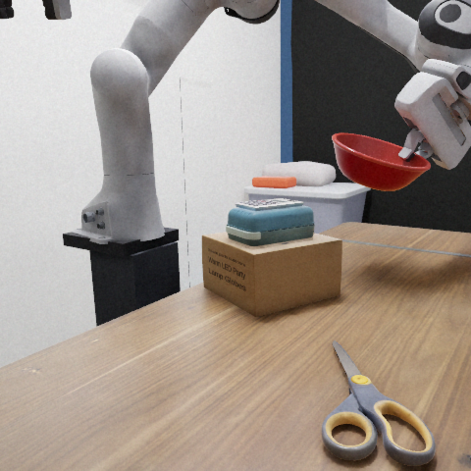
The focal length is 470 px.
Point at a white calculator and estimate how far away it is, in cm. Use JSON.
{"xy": [283, 204], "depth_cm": 66.5}
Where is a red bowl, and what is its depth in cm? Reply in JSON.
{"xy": [361, 162], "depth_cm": 70.7}
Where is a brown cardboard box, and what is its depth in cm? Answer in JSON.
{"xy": [293, 268], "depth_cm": 63.8}
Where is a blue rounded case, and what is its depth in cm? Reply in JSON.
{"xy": [283, 227], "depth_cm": 65.5}
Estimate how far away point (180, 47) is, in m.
0.961
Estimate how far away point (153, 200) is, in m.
1.018
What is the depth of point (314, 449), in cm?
36.1
